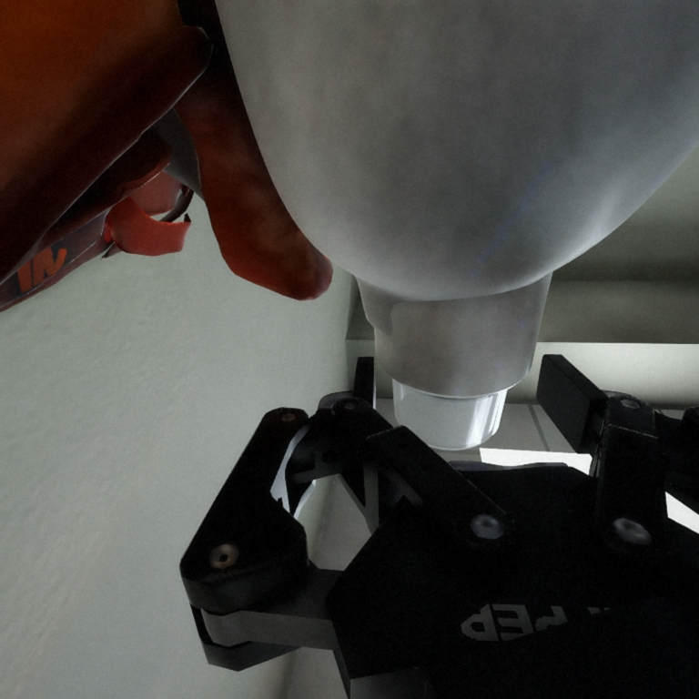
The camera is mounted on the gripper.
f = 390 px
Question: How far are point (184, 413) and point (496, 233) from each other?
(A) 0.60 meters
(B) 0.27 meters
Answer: A

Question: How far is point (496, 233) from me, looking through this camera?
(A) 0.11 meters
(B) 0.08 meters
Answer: B

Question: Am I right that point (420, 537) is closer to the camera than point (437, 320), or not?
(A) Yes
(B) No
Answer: A

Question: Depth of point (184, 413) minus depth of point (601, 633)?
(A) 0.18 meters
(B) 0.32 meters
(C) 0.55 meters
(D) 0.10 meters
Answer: C

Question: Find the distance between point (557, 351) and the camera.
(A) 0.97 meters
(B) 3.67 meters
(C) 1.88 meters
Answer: C

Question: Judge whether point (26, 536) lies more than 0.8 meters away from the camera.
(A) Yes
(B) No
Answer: B

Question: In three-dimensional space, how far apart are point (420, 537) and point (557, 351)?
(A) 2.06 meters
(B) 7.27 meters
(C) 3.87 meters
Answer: A

